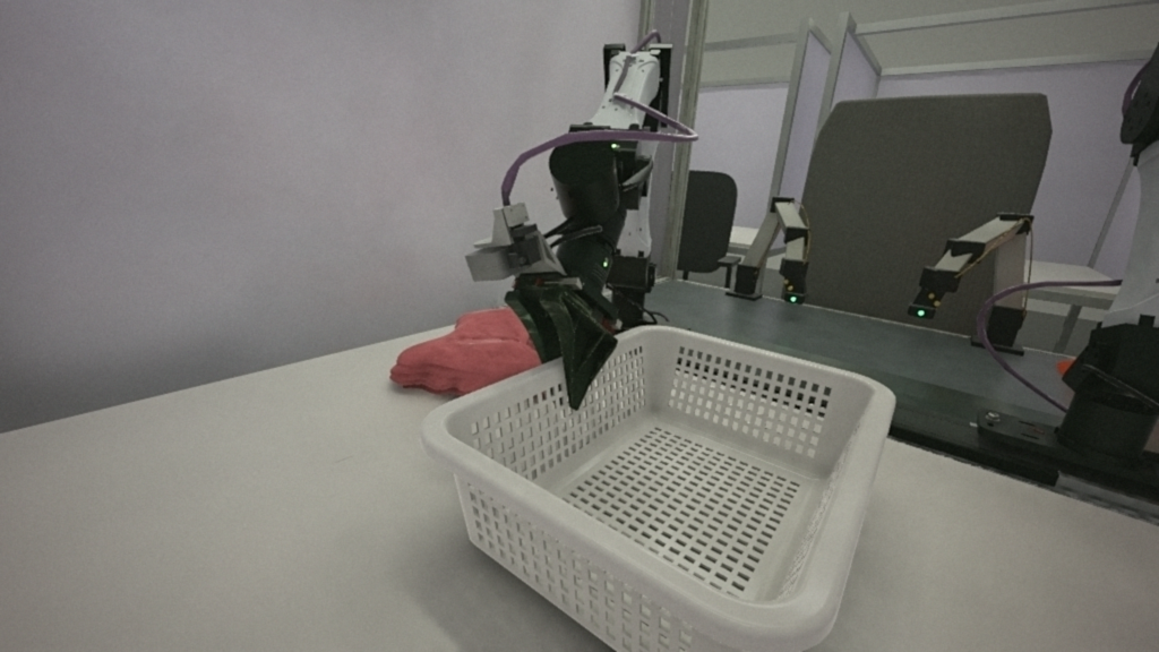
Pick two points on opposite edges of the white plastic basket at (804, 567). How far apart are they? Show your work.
Real size: about 25.9 cm
Edge pixels: (420, 432), (856, 542)
Size in pixels = sqrt((856 - 420)^2 + (542 - 432)^2) = 450 px
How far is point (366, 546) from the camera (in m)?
0.35
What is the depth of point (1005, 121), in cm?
110.7
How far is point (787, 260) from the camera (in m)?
1.15
